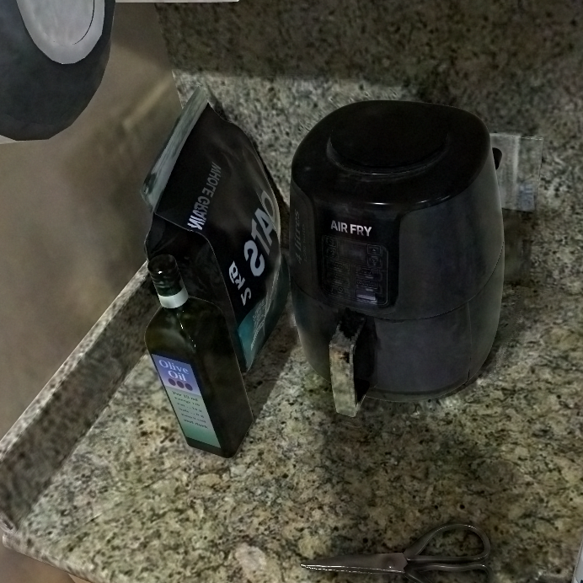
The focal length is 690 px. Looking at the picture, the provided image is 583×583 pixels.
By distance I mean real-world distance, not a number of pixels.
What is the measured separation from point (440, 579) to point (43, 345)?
0.556 metres

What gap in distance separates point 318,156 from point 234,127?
10.95 inches

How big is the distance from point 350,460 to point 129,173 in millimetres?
507

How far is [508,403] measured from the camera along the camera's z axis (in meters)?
0.906

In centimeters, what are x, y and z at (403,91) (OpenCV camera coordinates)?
(14.9, -26.7, 91.1)

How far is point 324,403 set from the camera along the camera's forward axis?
0.950m

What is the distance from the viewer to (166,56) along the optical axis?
3.345 ft

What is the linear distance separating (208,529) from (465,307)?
16.12 inches

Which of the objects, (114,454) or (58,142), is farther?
(114,454)

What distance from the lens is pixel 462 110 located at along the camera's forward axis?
2.732 feet

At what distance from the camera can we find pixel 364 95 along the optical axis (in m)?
0.938

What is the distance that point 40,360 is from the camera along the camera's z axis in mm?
886

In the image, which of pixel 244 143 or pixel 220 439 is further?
pixel 244 143

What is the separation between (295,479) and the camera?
0.869m

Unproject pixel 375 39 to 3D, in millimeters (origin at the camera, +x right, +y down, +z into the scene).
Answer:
(108, -324, 875)

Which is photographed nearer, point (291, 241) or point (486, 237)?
point (486, 237)

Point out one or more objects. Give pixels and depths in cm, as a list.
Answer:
- dark glass oil bottle [194,350]: 76.1 cm
- black air fryer [396,172]: 74.8 cm

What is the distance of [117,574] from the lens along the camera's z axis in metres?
0.814
